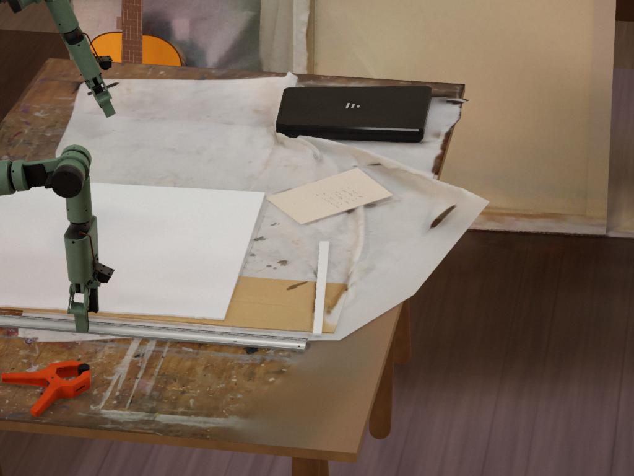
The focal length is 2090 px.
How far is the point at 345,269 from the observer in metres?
4.108

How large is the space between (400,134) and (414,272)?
57.1 centimetres

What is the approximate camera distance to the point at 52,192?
4.402 meters

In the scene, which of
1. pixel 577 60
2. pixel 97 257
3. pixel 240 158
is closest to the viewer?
pixel 97 257

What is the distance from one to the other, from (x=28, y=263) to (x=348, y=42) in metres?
1.779

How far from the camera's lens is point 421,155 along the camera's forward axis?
4.536 meters

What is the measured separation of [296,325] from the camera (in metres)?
3.923

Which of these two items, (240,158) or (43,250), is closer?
(43,250)

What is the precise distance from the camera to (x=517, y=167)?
18.701 feet

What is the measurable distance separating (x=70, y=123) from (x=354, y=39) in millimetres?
1210

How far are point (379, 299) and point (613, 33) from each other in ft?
5.931

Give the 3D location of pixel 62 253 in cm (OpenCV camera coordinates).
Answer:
(-50.9, 3.0, 416.9)

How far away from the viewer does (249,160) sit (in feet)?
14.851

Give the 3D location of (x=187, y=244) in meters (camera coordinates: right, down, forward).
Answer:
(-0.261, 0.013, 4.194)

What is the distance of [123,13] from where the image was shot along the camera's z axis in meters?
5.775

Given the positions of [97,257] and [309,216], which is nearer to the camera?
[97,257]

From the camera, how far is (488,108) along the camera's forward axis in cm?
567.1

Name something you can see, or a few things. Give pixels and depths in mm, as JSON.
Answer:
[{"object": "white strip", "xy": [322, 288], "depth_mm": 4031}, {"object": "orange spring clamp", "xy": [58, 388], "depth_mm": 3711}, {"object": "beige paper note", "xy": [300, 209], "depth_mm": 4323}, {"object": "black rectangular slab", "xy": [318, 107], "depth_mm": 4676}, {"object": "tan rectangular board", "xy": [285, 295], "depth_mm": 4019}]
